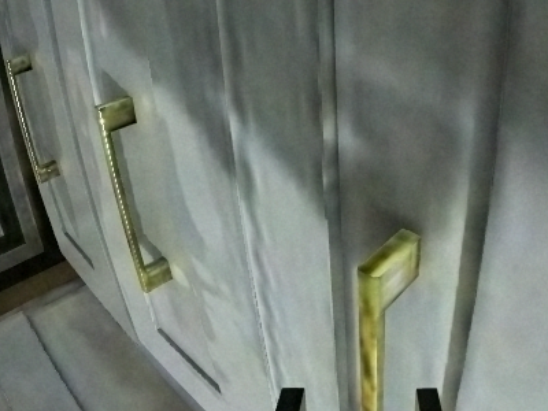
Looking through the camera, the surface at <132, 352> is about 71.3 cm away.
From the look of it, the surface at <519, 17> is 11.1 cm from the camera.
From the surface at <188, 78> to the surface at <86, 333> it is 60.3 cm.
